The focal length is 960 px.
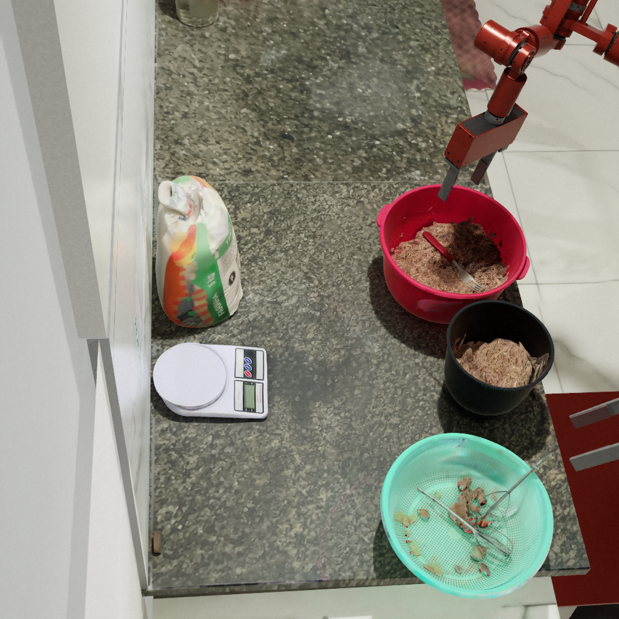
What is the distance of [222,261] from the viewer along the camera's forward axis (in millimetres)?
1824

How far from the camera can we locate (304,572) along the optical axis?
5.408ft

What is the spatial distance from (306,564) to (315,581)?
0.03m

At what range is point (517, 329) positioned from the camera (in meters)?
1.85

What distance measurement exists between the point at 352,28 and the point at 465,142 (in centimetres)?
93.9

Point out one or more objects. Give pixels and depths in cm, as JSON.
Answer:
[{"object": "white kitchen scale", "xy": [243, 372], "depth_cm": 185.2}, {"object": "metal beater", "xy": [481, 535], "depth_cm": 167.9}, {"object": "black bowl", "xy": [513, 328], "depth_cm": 185.5}, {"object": "red bowl", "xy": [396, 214], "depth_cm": 198.8}]

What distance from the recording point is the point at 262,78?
238.6cm

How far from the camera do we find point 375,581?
65.32 inches

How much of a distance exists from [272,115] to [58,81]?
1.62 meters

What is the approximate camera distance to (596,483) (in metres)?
2.39

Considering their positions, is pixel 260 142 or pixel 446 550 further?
pixel 260 142

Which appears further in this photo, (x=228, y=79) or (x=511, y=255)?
(x=228, y=79)

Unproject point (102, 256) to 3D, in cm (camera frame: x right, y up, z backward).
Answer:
(-21.2, 5.4, -98.0)

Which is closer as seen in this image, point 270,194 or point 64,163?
point 64,163

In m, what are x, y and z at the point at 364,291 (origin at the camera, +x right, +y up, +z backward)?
(0.117, 0.038, -2.019)

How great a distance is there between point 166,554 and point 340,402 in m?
0.44

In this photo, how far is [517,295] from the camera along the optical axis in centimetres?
204.7

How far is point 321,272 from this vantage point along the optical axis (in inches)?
80.31
